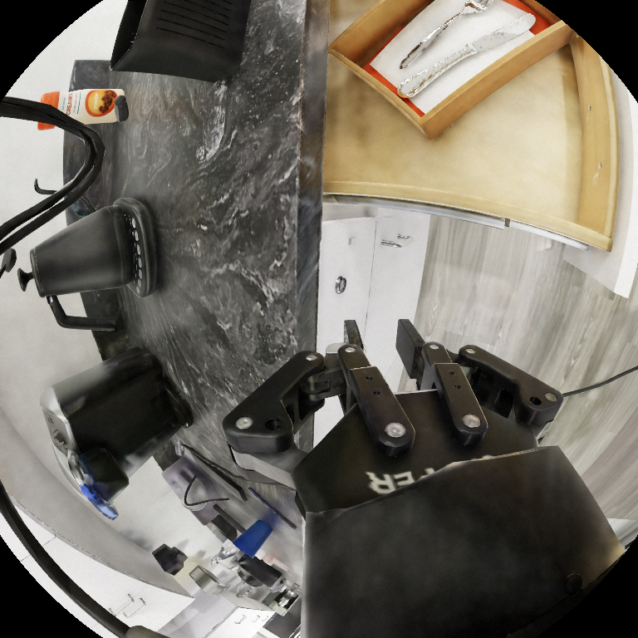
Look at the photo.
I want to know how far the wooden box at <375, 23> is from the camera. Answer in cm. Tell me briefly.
Roughly 16.2 centimetres.
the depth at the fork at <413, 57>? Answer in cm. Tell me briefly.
I'd say 18.4 centimetres.
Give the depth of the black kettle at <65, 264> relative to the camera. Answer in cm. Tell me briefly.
It's 24.7 centimetres away.
